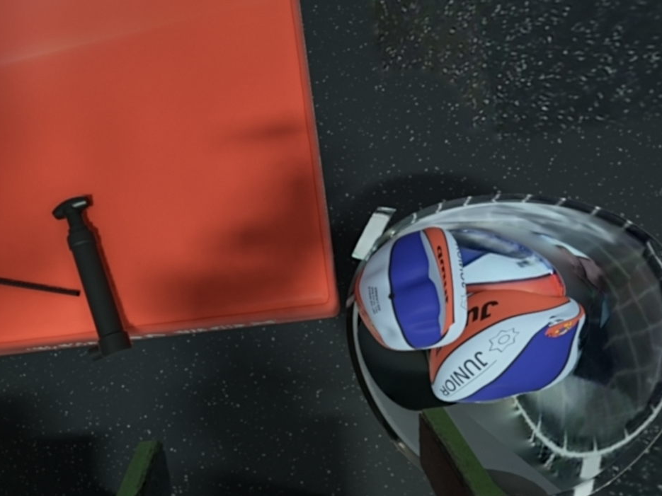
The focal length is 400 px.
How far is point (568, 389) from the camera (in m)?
0.601
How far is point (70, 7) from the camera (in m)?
0.592
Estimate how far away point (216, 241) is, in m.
0.510
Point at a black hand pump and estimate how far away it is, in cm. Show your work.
Pixel: (101, 289)
Opposite edges: (66, 199), (112, 356)
Size in pixels = sqrt((112 - 66)**2 + (356 - 199)**2) = 164 px
Actual size ~ 21.4 cm
Distance from the camera = focal length * actual size / size in pixels = 400 * 21.4 / 164 = 52.2 cm
